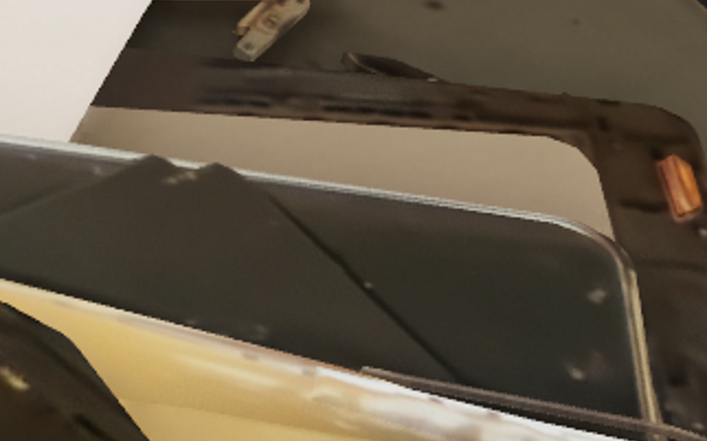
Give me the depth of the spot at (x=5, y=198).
44.6cm.
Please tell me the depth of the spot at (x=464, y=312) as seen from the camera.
45.5cm.
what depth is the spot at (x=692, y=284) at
48.2cm.
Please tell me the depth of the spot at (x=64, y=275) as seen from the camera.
44.1cm.
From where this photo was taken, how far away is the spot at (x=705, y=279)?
48.3cm.
